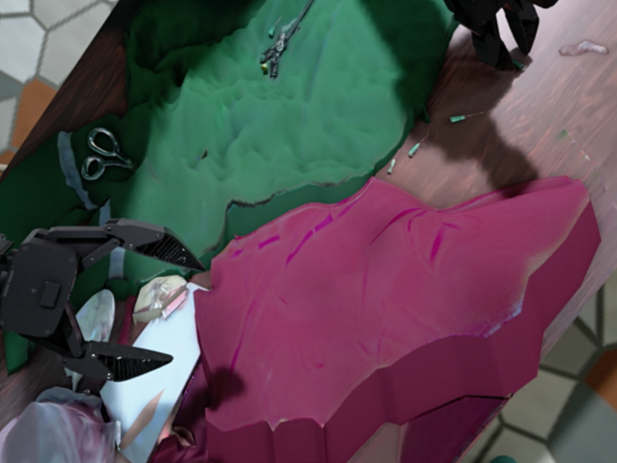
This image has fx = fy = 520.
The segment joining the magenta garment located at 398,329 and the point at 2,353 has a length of 68.3 centimetres.
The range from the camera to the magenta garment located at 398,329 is 66.7 centimetres.
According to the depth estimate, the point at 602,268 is 64.8 centimetres from the camera.
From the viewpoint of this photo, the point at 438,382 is 68.1 centimetres away.
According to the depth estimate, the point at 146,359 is 50.9 centimetres from the camera.
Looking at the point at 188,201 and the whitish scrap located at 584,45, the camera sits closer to the whitish scrap located at 584,45.
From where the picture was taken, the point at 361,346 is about 68.5 centimetres away.
